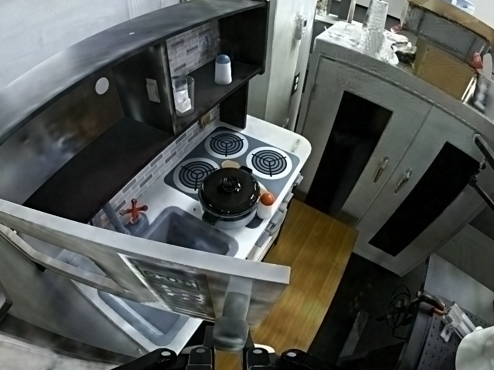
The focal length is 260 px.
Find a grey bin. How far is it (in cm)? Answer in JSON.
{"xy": [431, 21], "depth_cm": 47.7}
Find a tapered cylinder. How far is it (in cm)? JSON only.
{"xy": [369, 38], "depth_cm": 65.2}
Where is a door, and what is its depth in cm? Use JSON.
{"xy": [176, 281], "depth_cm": 14.0}
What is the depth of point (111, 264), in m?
0.147
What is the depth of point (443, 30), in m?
0.472
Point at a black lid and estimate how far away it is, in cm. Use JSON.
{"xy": [236, 194], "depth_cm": 49.5}
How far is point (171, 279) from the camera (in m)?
0.139
